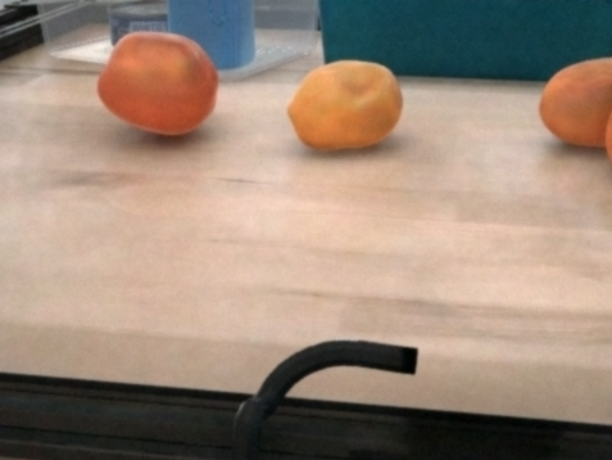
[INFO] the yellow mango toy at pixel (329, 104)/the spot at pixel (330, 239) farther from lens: The yellow mango toy at pixel (329, 104).
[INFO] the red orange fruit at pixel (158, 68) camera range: 57.6 cm.
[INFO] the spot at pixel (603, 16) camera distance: 72.3 cm.
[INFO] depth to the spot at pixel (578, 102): 56.7 cm.
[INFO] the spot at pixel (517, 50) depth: 74.7 cm.
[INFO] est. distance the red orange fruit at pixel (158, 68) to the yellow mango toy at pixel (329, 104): 10.7 cm.
